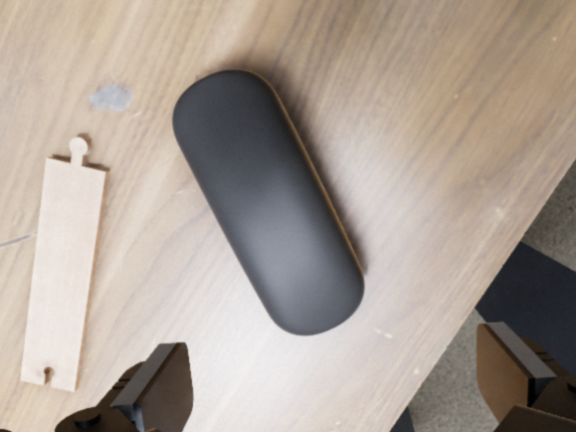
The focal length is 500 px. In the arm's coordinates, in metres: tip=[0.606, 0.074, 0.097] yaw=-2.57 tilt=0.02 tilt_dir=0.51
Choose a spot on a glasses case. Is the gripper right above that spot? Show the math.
Glasses case: at (245, 167)
Where the gripper would land: (334, 256)
Gap right in the picture ≈ -0.045 m
Gap up in the picture ≈ 0.052 m
Picture right, in the arm's axes = (cos(yaw), sin(yaw)) = (cos(-2.57), sin(-2.57)) = (-0.841, -0.541)
Picture up, in the arm's axes = (-sin(yaw), cos(yaw)) = (0.541, -0.841)
Move = gap right × picture right + gap up × picture up = -0.045 × (-0.841, -0.541) + 0.052 × (0.541, -0.841) = (0.066, -0.019) m
New position = tip + move = (0.606, 0.074) + (0.066, -0.019) = (0.672, 0.055) m
Distance to move = √(0.066² + (-0.019)²) = 0.069 m
Lined up (within 0.02 m)? 0.069 ≥ 0.02, so no
